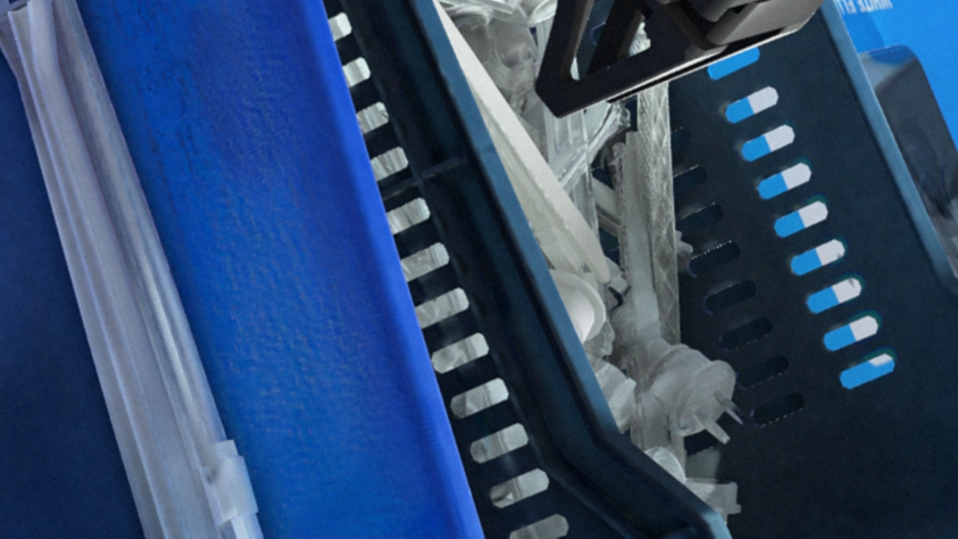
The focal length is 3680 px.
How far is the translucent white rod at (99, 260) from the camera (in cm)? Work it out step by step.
True size ≈ 1.7 cm
Opposite edges: (69, 270), (122, 254)
Apparent size = √((122 − 69)² + (270 − 254)²) = 55 px
Distance from the camera = focal length × true size ÷ apparent size = 3680 × 1.7 ÷ 55 = 113.7 cm
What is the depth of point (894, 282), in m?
1.679
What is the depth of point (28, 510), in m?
1.119
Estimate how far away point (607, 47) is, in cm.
131.8
